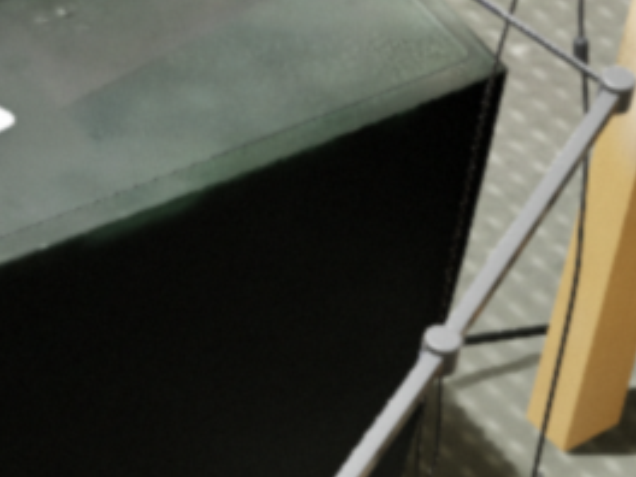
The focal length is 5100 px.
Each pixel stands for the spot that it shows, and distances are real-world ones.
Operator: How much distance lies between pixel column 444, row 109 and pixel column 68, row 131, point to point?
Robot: About 0.27 m.
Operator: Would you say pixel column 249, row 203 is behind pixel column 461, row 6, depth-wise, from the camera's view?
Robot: no
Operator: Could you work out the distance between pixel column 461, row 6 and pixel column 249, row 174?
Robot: roughly 0.88 m
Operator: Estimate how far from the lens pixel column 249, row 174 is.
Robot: Maybe 3.43 m.
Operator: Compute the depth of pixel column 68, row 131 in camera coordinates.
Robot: 3.42 m, roughly.
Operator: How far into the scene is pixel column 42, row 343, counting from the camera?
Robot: I'd estimate 3.41 m.
